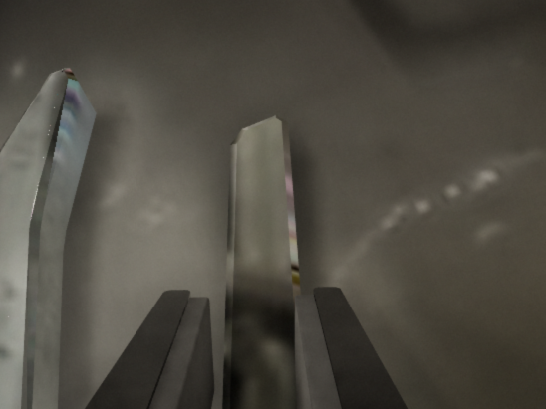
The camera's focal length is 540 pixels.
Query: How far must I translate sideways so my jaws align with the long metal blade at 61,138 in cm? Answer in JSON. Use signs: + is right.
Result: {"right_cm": -3.6}
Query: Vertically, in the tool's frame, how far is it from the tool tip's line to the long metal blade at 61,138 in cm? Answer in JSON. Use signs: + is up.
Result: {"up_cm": 3.1}
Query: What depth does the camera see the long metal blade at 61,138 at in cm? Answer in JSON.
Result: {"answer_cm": 9.9}
